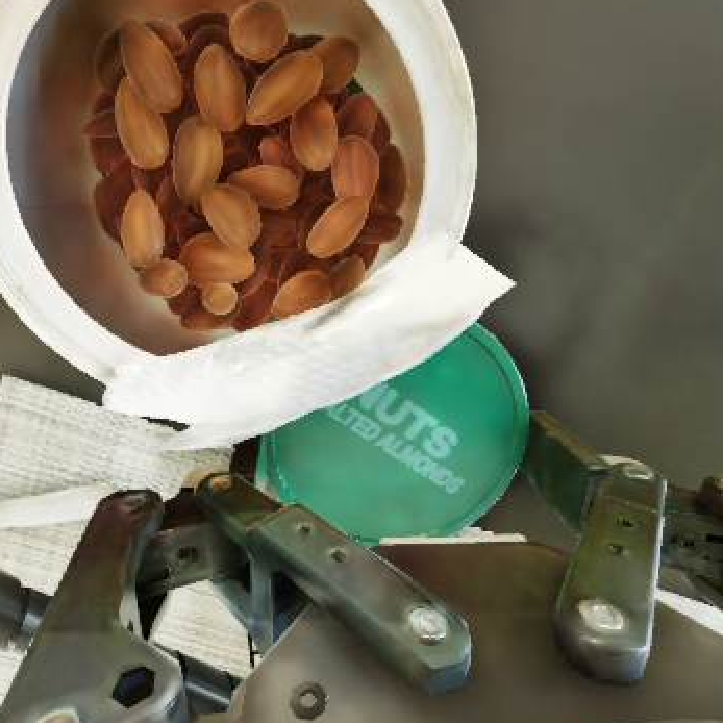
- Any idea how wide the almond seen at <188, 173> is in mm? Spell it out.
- eleven millimetres
